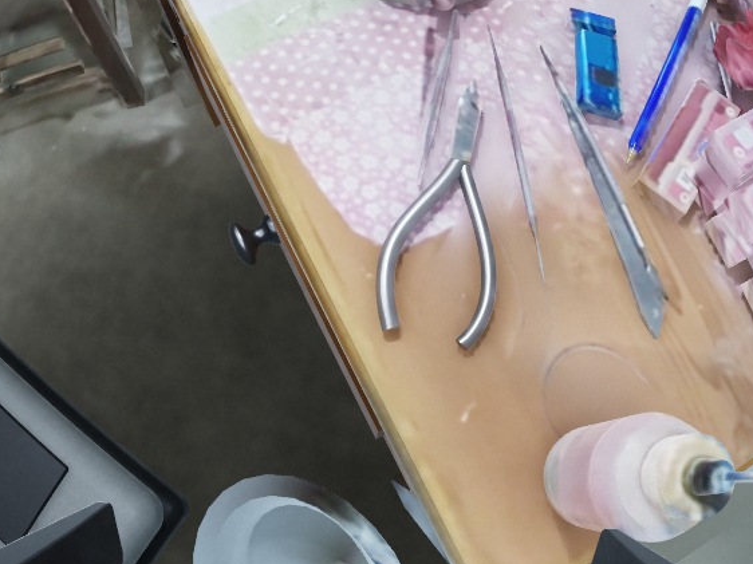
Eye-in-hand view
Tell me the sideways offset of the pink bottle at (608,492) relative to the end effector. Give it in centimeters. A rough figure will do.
8 cm right
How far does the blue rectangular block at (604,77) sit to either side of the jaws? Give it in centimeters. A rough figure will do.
12 cm right
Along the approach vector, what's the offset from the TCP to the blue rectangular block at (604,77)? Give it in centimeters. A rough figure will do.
25 cm
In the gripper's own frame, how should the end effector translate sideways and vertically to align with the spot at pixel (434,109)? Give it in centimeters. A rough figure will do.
3 cm right, then 6 cm up
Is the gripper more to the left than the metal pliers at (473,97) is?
yes
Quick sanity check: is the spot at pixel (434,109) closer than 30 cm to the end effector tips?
yes
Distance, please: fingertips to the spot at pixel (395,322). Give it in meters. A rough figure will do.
0.18 m
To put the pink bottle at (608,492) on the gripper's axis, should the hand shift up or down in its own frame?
down
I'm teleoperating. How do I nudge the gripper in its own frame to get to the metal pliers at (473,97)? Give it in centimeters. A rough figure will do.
5 cm right, then 7 cm up, then 24 cm forward
